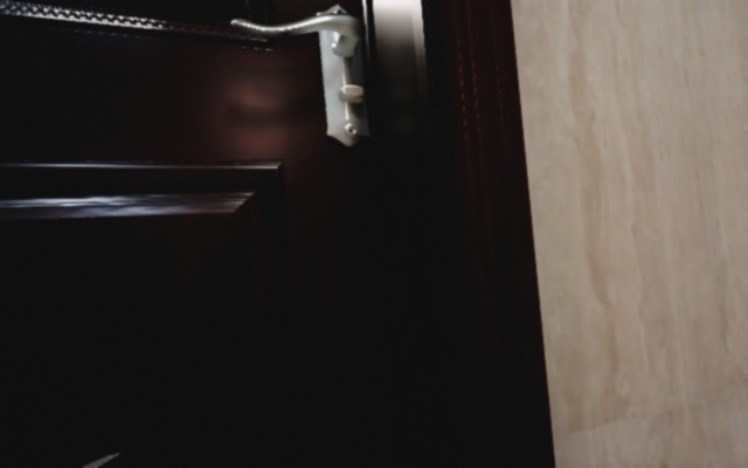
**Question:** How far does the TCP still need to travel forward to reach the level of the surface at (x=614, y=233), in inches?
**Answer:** 11.7 in.

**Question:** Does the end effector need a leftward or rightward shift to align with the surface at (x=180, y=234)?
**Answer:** Left.

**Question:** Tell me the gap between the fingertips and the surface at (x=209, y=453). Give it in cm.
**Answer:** 35.4 cm.

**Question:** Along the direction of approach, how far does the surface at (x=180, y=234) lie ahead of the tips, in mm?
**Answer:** 278 mm.

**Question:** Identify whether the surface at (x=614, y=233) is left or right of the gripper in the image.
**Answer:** Right.

